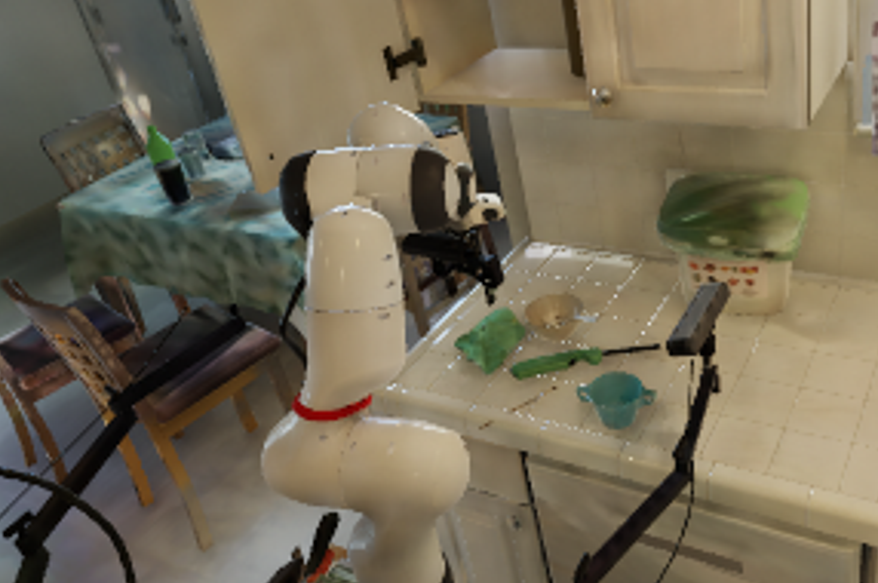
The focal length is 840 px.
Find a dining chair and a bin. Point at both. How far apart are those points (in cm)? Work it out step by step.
Dining chair: at (41, 375), depth ≈ 267.9 cm
Bin: at (701, 222), depth ≈ 163.0 cm
Gap in the image plane ≈ 198.3 cm
Depth gap = 267.9 - 163.0 = 104.9 cm
Total distance = √(gap in the image plane² + depth gap²) = √(198.3² + 104.9²) = 224.3 cm
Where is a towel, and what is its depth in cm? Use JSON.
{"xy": [508, 332], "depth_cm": 176.0}
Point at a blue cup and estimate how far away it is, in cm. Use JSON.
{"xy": [621, 397], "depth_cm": 152.4}
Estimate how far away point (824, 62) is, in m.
1.369
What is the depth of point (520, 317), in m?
1.828
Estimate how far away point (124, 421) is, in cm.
141.3
